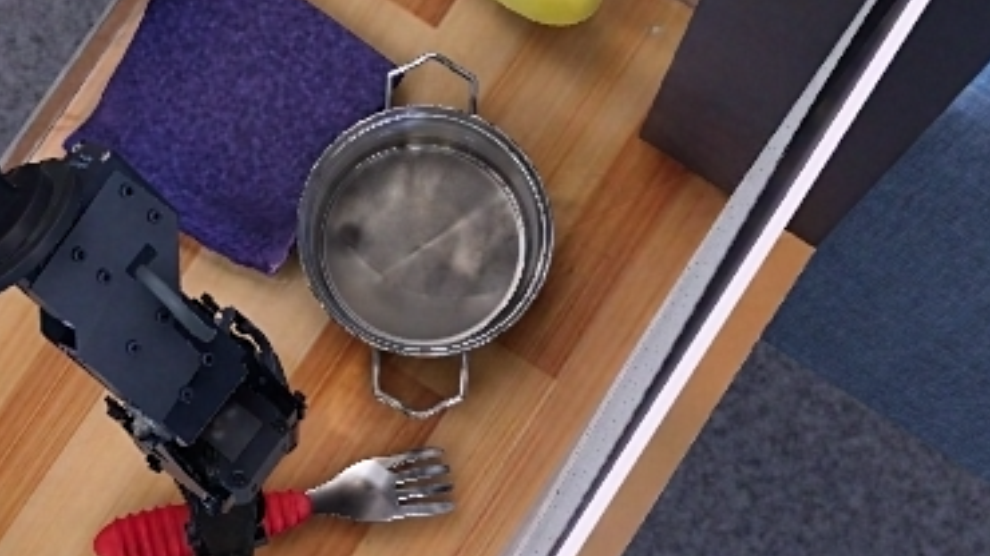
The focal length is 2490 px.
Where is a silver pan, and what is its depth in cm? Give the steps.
Pixel: (437, 191)
Edges: (318, 301), (537, 168)
Apparent size = sqrt((537 - 318)^2 + (301 - 168)^2) = 256 px
Actual size ≈ 10.2 cm
Depth = focal length * actual size / apparent size = 2490 * 10.2 / 256 = 99.2 cm
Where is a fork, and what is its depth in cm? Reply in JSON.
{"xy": [378, 501], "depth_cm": 98.2}
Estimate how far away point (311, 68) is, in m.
1.022
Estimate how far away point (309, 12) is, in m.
1.025
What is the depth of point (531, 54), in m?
1.030
